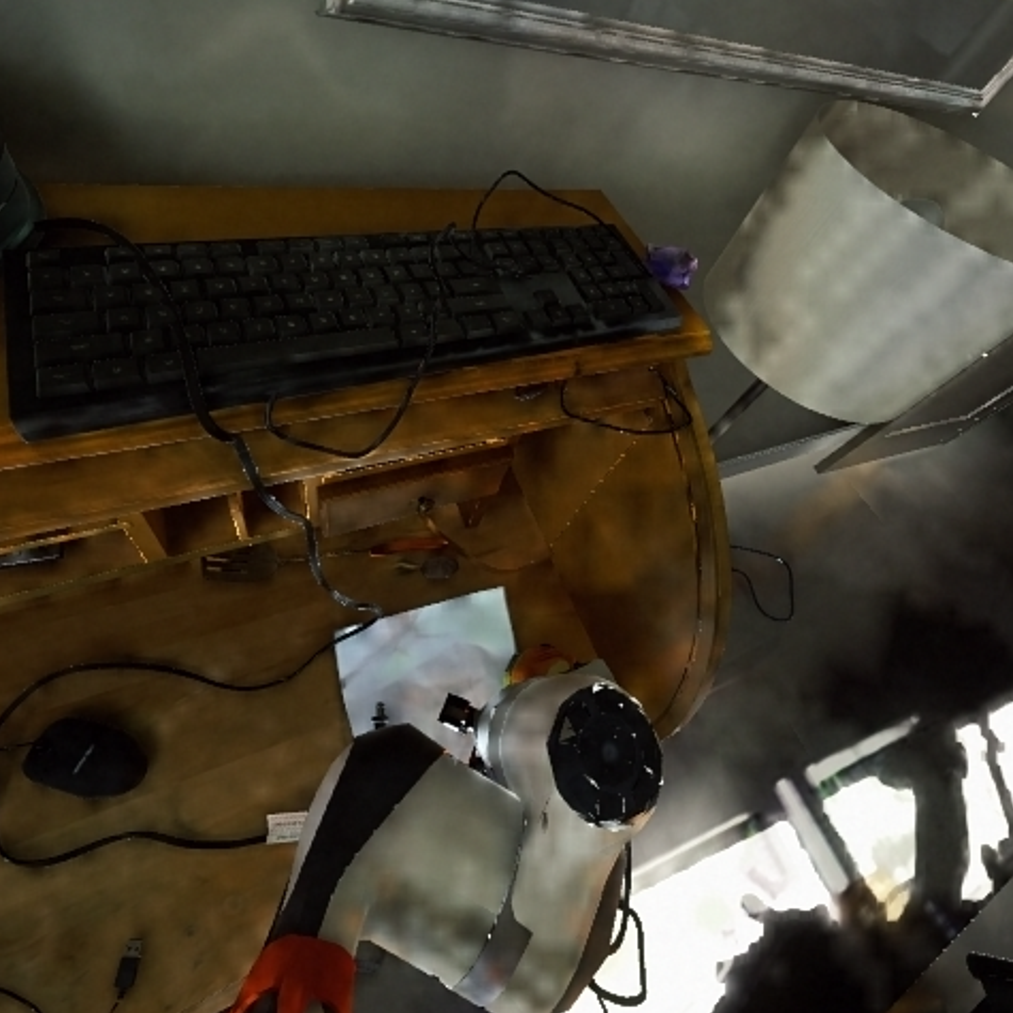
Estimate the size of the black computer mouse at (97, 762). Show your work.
True size: about 10.9 cm
Endpoints: (34, 741), (144, 778)
Size in the image = sqrt((144 - 34)^2 + (778 - 741)^2) = 116 px
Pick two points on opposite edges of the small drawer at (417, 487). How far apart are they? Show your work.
True size: about 20.7 cm
Endpoints: (317, 512), (509, 466)
Size in the image = sqrt((509 - 317)^2 + (512 - 466)^2) = 197 px
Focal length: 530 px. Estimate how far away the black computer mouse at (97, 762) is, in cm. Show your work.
Distance from the camera = focal length * true size / size in the image = 530 * 10.9 / 116 = 49.8 cm
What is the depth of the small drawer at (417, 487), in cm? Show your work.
Distance from the camera = focal length * true size / size in the image = 530 * 20.7 / 197 = 55.7 cm
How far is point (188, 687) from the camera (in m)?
0.587
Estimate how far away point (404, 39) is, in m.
0.433
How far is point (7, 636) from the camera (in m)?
0.572
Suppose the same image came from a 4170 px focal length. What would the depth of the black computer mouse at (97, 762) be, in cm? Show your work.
Distance from the camera = focal length * true size / size in the image = 4170 * 10.9 / 116 = 391.8 cm
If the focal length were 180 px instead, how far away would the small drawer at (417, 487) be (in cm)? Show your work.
Distance from the camera = focal length * true size / size in the image = 180 * 20.7 / 197 = 18.9 cm
